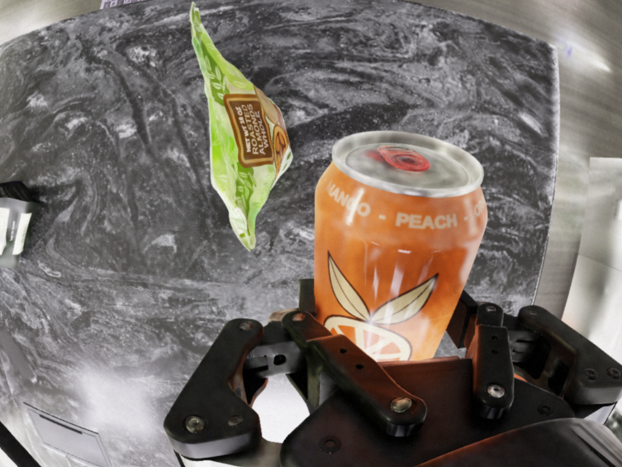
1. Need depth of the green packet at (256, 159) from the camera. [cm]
24.0 cm.
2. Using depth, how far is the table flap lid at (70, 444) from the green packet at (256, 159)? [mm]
731 mm.
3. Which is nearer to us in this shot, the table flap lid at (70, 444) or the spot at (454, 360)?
The spot at (454, 360).
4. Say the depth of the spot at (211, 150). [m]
0.165 m.
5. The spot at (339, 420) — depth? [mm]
71 mm.
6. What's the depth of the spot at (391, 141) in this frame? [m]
0.131 m.
